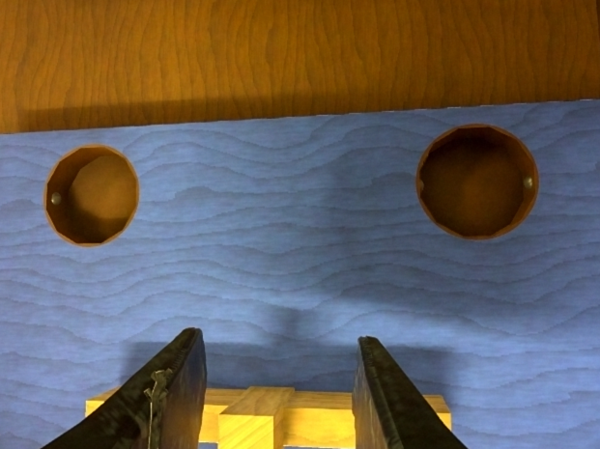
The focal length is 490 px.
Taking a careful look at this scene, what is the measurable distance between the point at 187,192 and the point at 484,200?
0.312 feet

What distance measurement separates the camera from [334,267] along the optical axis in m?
0.15

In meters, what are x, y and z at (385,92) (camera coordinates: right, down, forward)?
(0.030, -0.046, 0.172)

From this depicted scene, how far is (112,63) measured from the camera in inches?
7.47

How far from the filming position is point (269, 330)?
0.15 meters

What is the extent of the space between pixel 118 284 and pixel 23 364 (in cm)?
4.2

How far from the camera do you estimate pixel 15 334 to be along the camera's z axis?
165 millimetres

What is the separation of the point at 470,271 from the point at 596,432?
0.177 ft

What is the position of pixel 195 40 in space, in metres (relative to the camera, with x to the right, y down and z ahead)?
(-0.039, -0.069, 0.185)

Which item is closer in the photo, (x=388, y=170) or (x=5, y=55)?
(x=388, y=170)

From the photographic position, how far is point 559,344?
13.9 centimetres

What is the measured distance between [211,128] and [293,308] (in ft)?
0.21

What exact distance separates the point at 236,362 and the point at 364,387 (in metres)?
0.08

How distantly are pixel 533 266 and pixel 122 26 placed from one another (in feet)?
0.55

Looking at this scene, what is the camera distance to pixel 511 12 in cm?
16.7

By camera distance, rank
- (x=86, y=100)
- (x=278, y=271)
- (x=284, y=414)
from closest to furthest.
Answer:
(x=284, y=414)
(x=278, y=271)
(x=86, y=100)

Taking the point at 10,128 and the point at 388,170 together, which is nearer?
the point at 388,170

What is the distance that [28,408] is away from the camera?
0.16m

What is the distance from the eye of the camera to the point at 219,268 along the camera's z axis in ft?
0.51

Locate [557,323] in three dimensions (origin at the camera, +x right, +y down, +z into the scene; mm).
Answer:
(73, 28, 139)

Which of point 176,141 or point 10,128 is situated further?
point 10,128

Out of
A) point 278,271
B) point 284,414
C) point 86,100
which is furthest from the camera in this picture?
point 86,100

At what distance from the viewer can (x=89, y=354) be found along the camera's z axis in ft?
0.53
